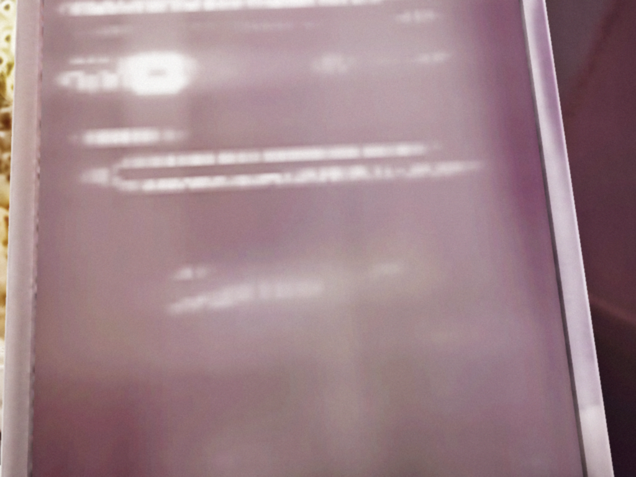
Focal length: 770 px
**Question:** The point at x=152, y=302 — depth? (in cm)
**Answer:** Around 10.6 cm

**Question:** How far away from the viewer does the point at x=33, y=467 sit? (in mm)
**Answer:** Around 100 mm

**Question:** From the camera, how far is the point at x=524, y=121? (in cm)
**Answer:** Around 11.4 cm

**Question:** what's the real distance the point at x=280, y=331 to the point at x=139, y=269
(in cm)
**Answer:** Around 2.2 cm

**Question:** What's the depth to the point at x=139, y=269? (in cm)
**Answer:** Around 10.7 cm

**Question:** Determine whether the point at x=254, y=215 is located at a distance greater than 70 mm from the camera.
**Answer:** Yes

